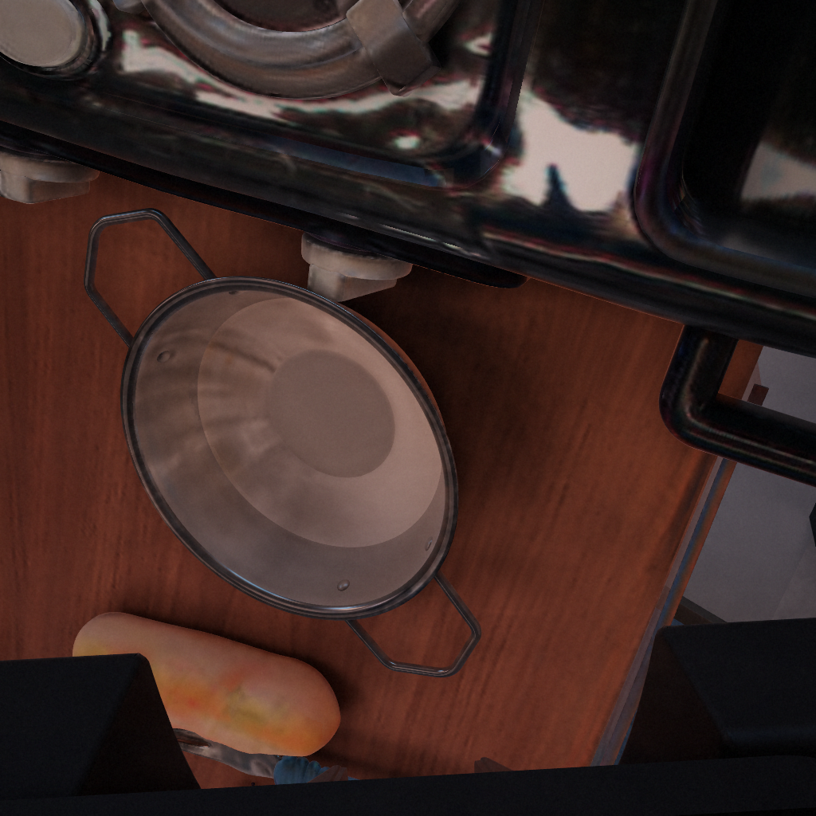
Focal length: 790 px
> what's the in-plane offset to the silver metal pot located at <306, 457> from the tool tip's line
[A] left 27 millimetres, then up 15 millimetres
[B] right 27 millimetres, then up 15 millimetres
[A] left 27 millimetres, then up 15 millimetres
> What distance along the pointing axis separates the jaws from the silver metal pot located at <306, 457>?
[A] 103 millimetres
[B] 190 millimetres
[A] 103 millimetres
> What's the gripper-frame vertical offset between the gripper's line and the spot at pixel <689, 125>?
[A] up 113 millimetres
[B] down 113 millimetres
[A] up 113 millimetres
> What side-to-side motion aligns the claw with the yellow elongated food located at <203, 703>?
[A] right 63 millimetres
[B] left 63 millimetres
[B] left 63 millimetres
> how far do I still have to push forward to be even with the yellow elongated food located at <203, 703>
[A] 87 millimetres
[B] 149 millimetres
[A] 87 millimetres
> Quick one: gripper-relative move to the spot at pixel <715, 372>, all three components?
[A] right 59 millimetres, then up 71 millimetres, then forward 30 millimetres
[B] left 59 millimetres, then up 71 millimetres, then forward 30 millimetres
[C] right 59 millimetres, then down 71 millimetres, then forward 30 millimetres
[D] left 59 millimetres, then down 71 millimetres, then forward 30 millimetres
[A] right 59 millimetres, then up 71 millimetres, then forward 30 millimetres
> how should u move the fingers to reach the spot at pixel <800, 88> (side, height, depth)
[A] right 77 millimetres, then up 120 millimetres, then forward 54 millimetres
[B] left 77 millimetres, then down 120 millimetres, then forward 54 millimetres
[C] right 77 millimetres, then down 120 millimetres, then forward 54 millimetres
[D] left 77 millimetres, then up 120 millimetres, then forward 54 millimetres
[A] right 77 millimetres, then up 120 millimetres, then forward 54 millimetres
> How far do I shift left or right to line up with the spot at pixel <689, 125>?
[A] right 57 millimetres
[B] left 57 millimetres
[A] right 57 millimetres
